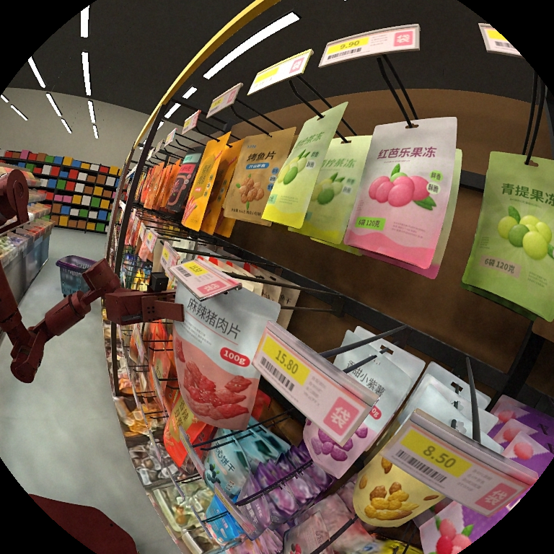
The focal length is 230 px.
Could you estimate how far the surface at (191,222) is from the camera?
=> 523 mm
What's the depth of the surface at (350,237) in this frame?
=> 277 mm
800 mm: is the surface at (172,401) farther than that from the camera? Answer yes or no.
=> No
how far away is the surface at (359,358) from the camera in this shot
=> 272 mm
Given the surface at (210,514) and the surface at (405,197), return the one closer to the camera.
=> The surface at (405,197)
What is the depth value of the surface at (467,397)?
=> 205 mm
